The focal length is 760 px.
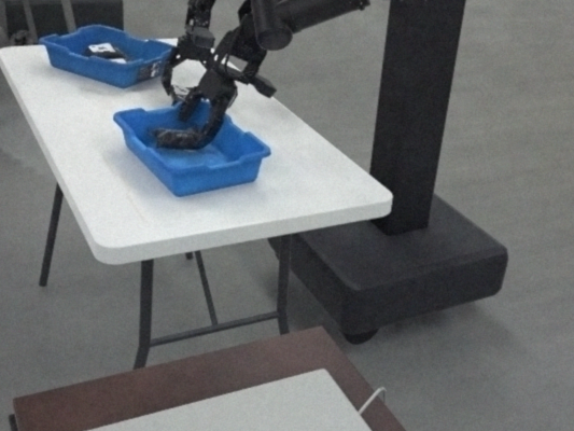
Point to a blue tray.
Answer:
(69, 53)

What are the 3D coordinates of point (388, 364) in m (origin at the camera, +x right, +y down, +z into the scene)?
(0.306, 0.450, 2.304)

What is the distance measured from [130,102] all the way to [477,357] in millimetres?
1298

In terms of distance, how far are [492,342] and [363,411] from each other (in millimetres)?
1799

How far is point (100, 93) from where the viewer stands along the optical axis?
201.2 cm

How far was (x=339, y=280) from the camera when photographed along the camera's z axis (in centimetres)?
218.6

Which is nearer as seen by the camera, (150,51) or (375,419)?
(375,419)

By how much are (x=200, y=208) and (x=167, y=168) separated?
0.102 meters

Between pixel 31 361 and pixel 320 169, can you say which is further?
pixel 31 361

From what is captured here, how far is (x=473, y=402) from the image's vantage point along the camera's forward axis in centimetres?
218.6

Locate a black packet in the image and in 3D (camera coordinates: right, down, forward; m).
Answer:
(175, 141), at (-0.247, -0.163, 1.689)

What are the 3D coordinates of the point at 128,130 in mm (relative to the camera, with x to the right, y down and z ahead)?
(-333, -178, 1614)

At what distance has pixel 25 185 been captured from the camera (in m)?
3.116

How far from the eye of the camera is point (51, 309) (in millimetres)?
2414

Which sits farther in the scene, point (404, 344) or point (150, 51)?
point (404, 344)

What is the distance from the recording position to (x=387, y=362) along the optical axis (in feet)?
7.589

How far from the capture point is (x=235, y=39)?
1591 mm

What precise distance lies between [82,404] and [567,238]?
8.894 ft

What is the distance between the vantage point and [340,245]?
91.56 inches
